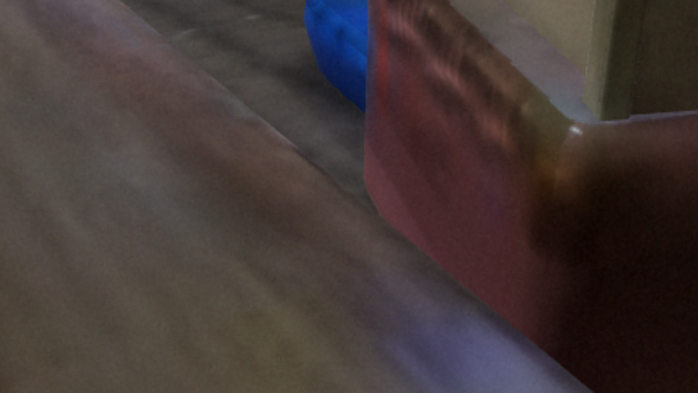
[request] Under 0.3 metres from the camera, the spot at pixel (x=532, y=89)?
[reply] yes
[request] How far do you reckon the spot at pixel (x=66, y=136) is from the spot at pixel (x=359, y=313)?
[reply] ~0.067 metres
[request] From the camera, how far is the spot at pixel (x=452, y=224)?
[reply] ~0.253 metres
